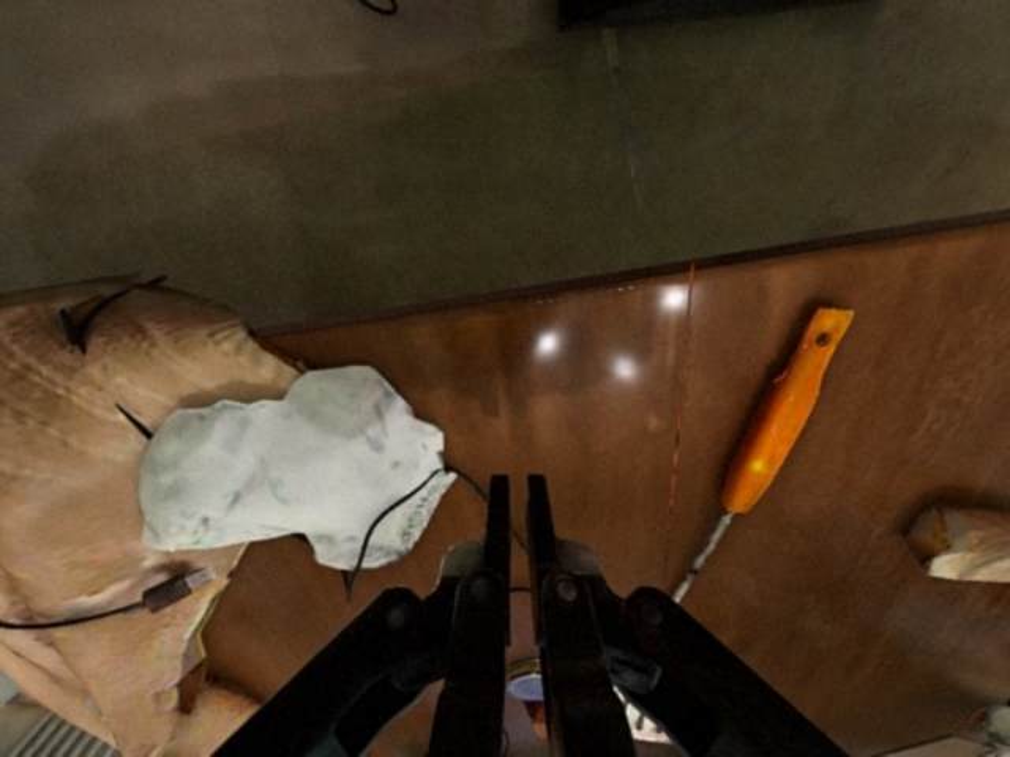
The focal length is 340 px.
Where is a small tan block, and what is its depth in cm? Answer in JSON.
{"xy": [987, 555], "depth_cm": 16.3}
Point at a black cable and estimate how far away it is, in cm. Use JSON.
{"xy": [171, 589], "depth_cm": 20.1}
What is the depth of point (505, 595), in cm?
8.4
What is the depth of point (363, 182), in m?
0.799
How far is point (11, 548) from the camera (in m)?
0.156
